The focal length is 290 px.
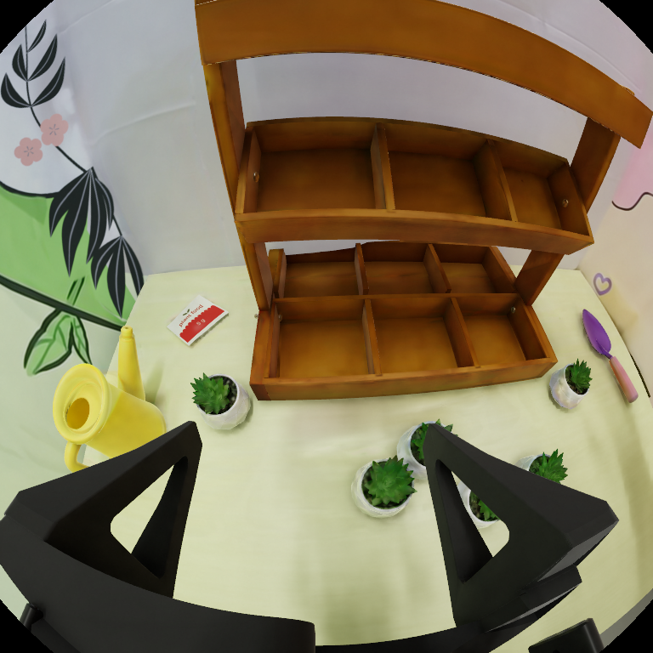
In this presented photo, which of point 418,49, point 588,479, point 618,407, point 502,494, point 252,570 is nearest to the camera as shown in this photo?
point 502,494

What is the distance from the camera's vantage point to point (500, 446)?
0.307m

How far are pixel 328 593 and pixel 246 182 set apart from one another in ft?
1.343

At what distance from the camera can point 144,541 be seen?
69mm

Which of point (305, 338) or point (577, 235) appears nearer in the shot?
point (577, 235)

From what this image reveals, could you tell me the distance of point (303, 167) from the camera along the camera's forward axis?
280 millimetres

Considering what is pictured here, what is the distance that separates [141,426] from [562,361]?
24.31 inches

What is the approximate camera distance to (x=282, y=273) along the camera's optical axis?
1.486 ft

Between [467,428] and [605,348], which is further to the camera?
[605,348]

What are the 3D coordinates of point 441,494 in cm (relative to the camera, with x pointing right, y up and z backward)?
(4.1, -6.0, -8.8)

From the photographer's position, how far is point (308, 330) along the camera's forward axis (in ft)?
1.378

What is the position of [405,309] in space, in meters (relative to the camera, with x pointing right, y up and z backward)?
(0.114, 0.024, -0.415)

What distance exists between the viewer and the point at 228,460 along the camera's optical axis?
307mm

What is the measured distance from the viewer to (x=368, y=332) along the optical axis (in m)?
0.366

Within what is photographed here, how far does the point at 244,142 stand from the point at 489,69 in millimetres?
220

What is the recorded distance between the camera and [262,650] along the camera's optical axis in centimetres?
2.1

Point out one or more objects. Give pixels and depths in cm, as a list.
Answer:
- purple trowel [627,385]: 31.4 cm
- succulent [574,388]: 30.5 cm
- yellow watering can [84,421]: 25.2 cm
- brown wooden divider rack [394,344]: 40.2 cm

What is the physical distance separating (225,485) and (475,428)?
12.27 inches
